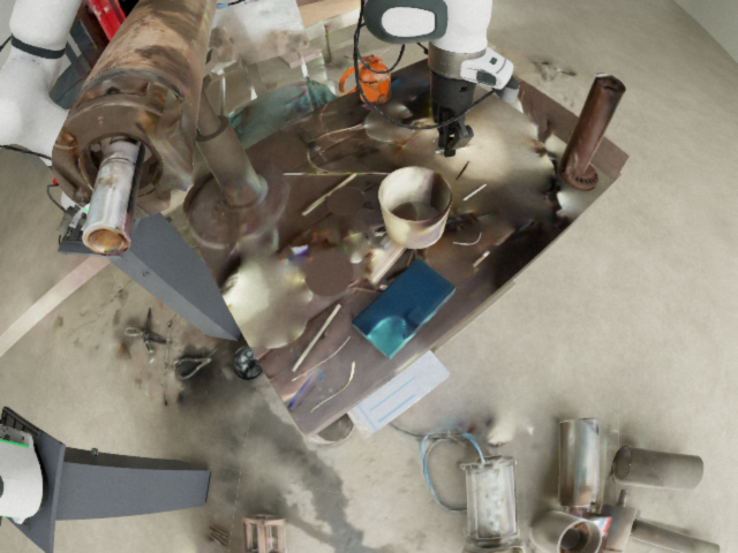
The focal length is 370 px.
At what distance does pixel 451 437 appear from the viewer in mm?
1064

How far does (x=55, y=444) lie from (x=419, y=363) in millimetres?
923

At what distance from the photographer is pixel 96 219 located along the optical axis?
20.3cm

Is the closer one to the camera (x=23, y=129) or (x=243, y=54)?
(x=23, y=129)

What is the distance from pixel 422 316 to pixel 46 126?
0.674 meters

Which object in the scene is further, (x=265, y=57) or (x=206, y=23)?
(x=265, y=57)

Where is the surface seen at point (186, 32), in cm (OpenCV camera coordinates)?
(-19.8, -26.4, 30.6)

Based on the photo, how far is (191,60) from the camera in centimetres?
30.0

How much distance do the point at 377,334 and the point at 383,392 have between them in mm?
573

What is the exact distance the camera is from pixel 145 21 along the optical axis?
277mm

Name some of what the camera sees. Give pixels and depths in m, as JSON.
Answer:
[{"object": "upright rusty pipe", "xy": [575, 168], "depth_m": 0.593}, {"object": "round open container", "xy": [427, 206], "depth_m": 0.609}, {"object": "shiny metal cylinder", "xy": [578, 499], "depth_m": 0.822}, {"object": "stout pipe", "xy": [634, 464], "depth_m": 0.831}]

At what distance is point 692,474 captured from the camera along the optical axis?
767 millimetres

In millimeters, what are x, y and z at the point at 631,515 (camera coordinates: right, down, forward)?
(804, 734, 762)

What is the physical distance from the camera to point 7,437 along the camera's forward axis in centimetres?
38.8

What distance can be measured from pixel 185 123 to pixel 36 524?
0.753 meters

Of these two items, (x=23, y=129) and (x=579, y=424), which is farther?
(x=579, y=424)

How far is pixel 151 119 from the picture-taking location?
22.5cm

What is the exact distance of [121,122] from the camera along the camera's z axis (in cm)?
21.6
